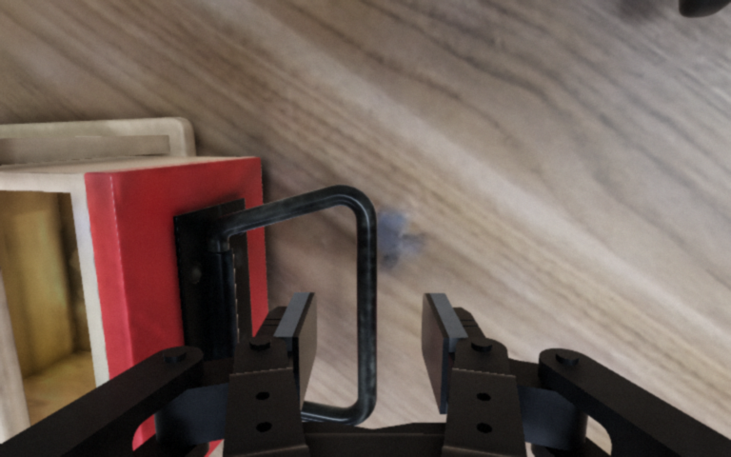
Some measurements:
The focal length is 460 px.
**how far is the point at (355, 135) off the gripper centerline, left or right?**
That's 0.6 centimetres left.

**Relative to where the hand is now, is the point at (196, 315) left or right?**
Easy: left.

**Advance the TCP 2.8 centimetres along its approach direction: would it remain short of the point at (355, 135)?**
Yes.

**Gripper-to-point at (639, 168) alignment offset, please.**
Adjust 10.6 centimetres right and 4.8 centimetres up.

